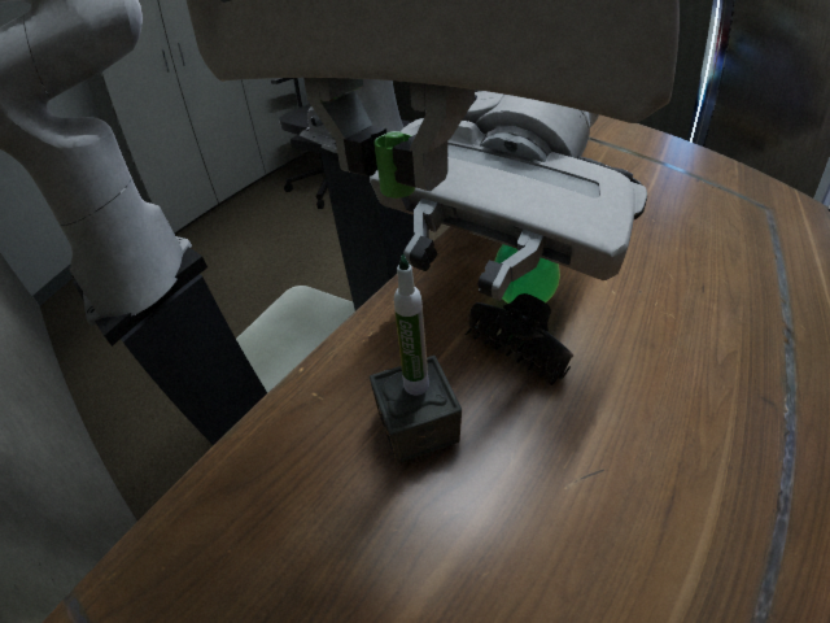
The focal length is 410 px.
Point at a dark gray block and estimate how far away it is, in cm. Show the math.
Position in the image: (396, 406)
Endpoints: (381, 420), (455, 395)
Size in pixels = √((455 − 381)² + (420 − 395)²) = 78 px
True size ≈ 5.8 cm
Depth = focal length × true size ÷ size in pixels = 410 × 5.8 ÷ 78 = 30.5 cm
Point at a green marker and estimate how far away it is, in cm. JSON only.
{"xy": [413, 334], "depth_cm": 23.9}
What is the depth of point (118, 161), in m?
0.36
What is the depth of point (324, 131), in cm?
72.3
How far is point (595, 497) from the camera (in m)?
0.27
